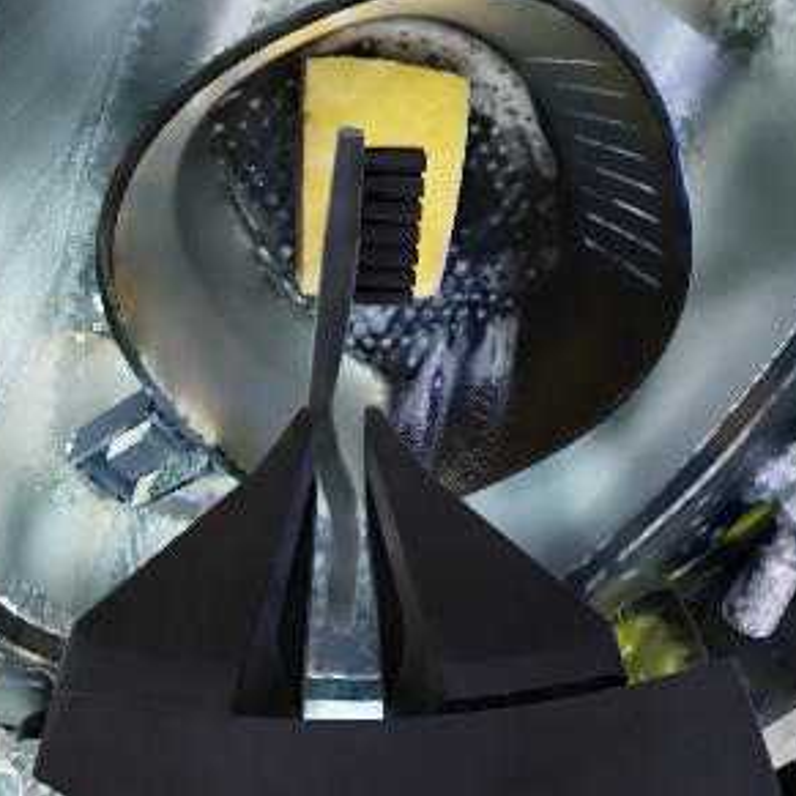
Prompt: How far am I from the chrome tap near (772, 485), measured at the fingertips? Tell me briefly.
Response: About 238mm straight-line.

